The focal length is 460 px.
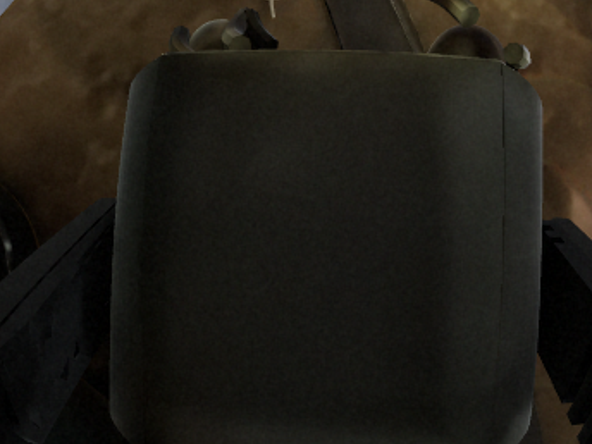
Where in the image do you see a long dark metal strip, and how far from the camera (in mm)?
(357, 21), 148 mm

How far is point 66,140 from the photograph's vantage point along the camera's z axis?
15.6 cm

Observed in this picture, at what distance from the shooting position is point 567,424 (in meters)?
0.153

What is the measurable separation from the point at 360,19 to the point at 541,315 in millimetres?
122

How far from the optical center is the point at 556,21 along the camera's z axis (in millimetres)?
148

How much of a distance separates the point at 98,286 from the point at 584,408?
0.217 ft

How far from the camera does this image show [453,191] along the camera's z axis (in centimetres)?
4.2

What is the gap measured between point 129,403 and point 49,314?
14 millimetres

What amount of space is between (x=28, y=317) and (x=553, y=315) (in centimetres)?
6.7

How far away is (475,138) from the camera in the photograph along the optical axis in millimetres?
43

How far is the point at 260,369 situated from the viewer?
0.140 feet

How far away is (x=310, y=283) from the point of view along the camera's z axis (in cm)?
4.3

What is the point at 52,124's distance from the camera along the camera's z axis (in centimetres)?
15.6

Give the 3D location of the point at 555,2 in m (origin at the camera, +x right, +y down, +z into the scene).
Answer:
(0.101, -0.087, 0.147)

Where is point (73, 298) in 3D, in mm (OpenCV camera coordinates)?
(-29, 10, 54)
